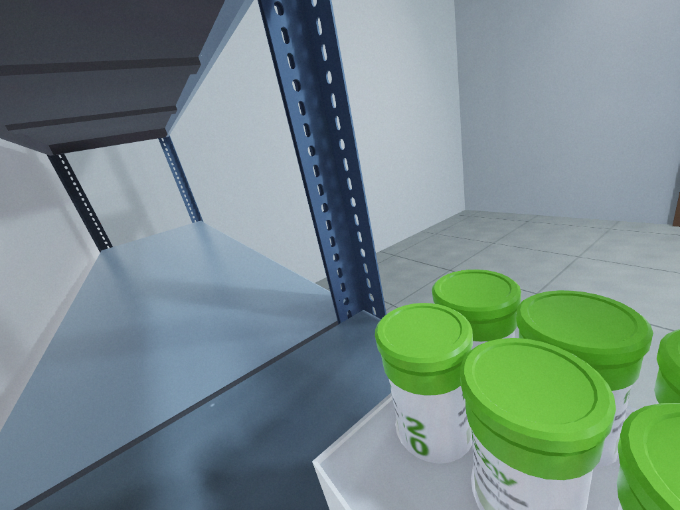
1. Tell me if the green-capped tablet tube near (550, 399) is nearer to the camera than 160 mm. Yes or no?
Yes
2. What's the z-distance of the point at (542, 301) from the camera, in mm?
101 mm
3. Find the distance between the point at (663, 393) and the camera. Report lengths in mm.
74 mm
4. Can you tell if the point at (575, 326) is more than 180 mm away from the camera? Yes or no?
No
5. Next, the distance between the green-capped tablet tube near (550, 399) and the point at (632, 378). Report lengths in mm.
35 mm
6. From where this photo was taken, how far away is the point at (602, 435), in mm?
60 mm
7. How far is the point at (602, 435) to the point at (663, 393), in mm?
31 mm
